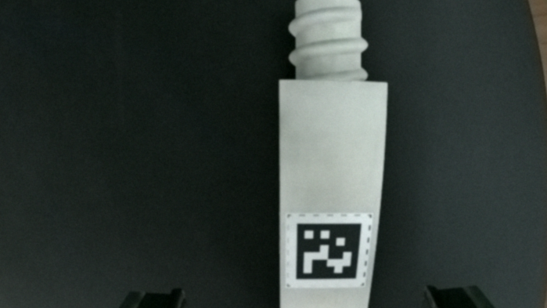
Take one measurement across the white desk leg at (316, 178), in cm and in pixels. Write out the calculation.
Real size ≈ 3.0 cm
Edge pixels: (280, 178), (382, 178)
Size in pixels = 382 - 280 = 102 px
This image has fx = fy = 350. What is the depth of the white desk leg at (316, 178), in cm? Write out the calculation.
Depth = focal length · real size / size in pixels = 350 · 3.0 / 102 = 10.3 cm
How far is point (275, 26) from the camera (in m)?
0.11
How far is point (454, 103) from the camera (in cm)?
11.9
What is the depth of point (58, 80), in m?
0.12
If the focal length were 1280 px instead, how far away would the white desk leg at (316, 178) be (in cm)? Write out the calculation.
Depth = focal length · real size / size in pixels = 1280 · 3.0 / 102 = 37.6 cm
